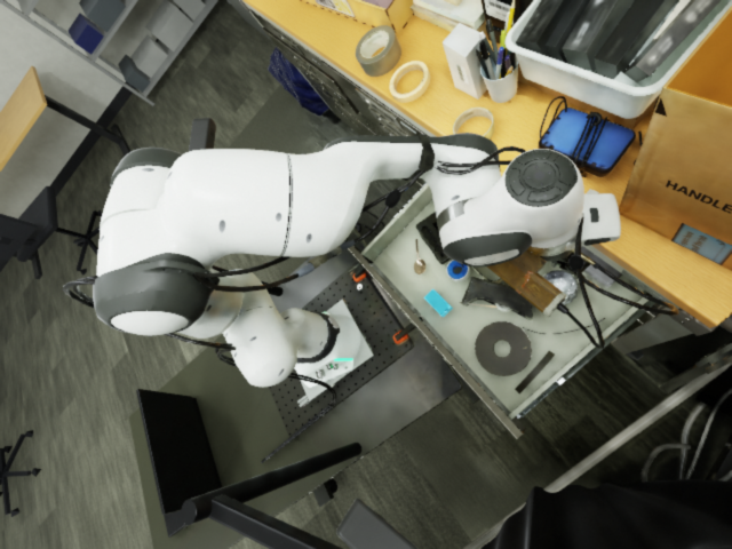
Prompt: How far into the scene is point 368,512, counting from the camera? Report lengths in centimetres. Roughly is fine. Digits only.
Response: 34

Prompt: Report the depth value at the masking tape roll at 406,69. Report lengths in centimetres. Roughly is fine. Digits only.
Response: 89

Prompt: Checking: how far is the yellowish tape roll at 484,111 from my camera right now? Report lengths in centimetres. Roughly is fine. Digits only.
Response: 75

